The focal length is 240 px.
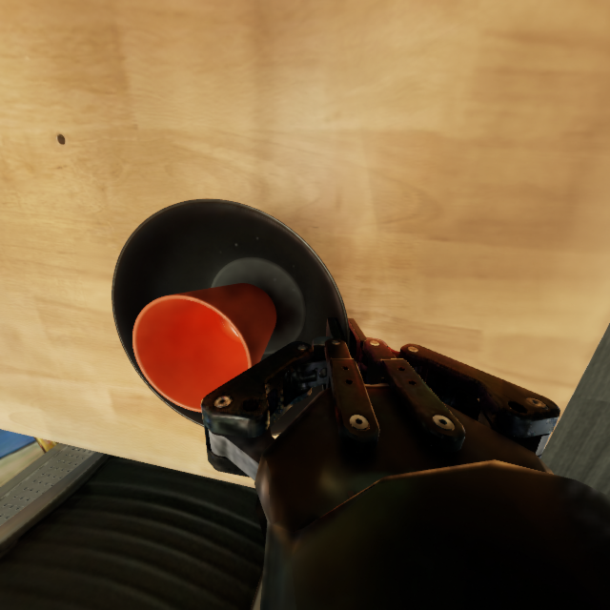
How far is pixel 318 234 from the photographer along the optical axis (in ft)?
0.727

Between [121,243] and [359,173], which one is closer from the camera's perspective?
[359,173]

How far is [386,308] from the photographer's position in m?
0.233

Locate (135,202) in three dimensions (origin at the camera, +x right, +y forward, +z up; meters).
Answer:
(-0.174, 0.243, 0.106)

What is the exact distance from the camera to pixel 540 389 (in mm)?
232

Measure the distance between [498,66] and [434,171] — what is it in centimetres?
7.1

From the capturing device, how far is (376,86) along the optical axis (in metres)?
0.179

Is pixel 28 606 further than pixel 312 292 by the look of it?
Yes

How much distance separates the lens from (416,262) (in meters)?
0.215

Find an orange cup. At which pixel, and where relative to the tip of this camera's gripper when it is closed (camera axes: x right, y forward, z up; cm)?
(187, 334), offset (-11.6, 1.2, -0.4)

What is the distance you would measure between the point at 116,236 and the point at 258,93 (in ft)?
0.678

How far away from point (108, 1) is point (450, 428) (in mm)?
369

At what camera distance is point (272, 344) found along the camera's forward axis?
0.734 ft

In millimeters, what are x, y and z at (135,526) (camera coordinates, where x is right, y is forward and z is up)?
(-271, 377, -355)

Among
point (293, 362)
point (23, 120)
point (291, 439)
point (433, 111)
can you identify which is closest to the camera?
point (291, 439)

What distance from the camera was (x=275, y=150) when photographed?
205mm

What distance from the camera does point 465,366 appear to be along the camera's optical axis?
0.107m

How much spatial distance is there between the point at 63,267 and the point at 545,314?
0.515 metres
